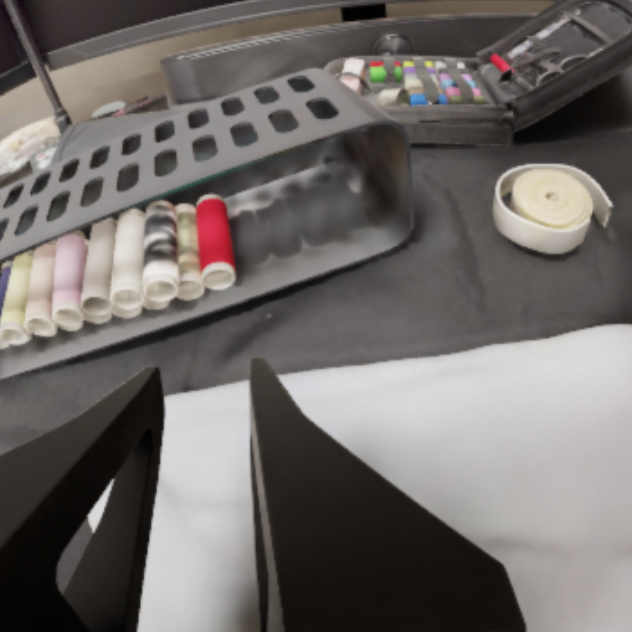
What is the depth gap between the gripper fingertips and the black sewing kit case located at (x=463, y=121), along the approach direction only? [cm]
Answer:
Estimated 19.2 cm.
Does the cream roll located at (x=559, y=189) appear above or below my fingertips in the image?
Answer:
The cream roll located at (x=559, y=189) appears above the fingertips in the image.
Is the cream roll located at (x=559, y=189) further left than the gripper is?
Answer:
no
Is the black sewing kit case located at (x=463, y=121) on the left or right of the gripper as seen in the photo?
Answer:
Right!
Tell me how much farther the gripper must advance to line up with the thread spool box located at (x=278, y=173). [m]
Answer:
Approx. 0.192 m.
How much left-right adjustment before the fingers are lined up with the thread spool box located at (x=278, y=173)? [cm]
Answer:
Maybe 2.5 cm to the right.
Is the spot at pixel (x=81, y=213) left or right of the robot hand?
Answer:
Left, as far as I can tell.
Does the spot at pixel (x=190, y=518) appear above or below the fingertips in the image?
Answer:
The spot at pixel (x=190, y=518) appears below the fingertips in the image.
